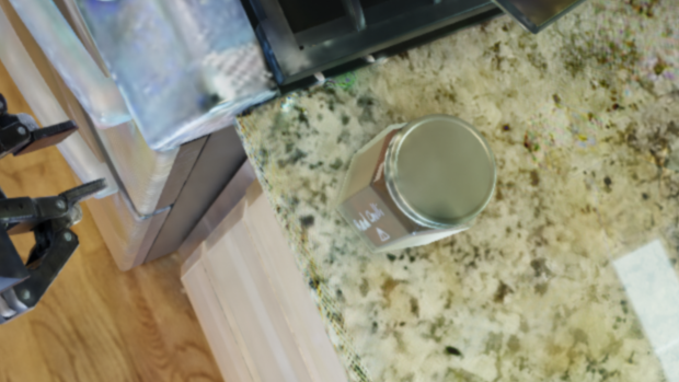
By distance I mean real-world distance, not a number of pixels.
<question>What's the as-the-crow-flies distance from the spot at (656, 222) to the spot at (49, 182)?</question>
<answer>41.5 in</answer>
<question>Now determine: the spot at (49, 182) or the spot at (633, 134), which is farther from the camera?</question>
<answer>The spot at (49, 182)</answer>
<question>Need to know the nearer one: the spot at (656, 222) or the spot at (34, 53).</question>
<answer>The spot at (656, 222)</answer>
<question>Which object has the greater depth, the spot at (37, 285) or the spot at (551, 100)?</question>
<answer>The spot at (551, 100)</answer>
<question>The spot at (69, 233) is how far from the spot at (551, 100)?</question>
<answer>14.0 in</answer>
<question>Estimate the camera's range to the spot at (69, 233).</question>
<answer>19.3 in</answer>
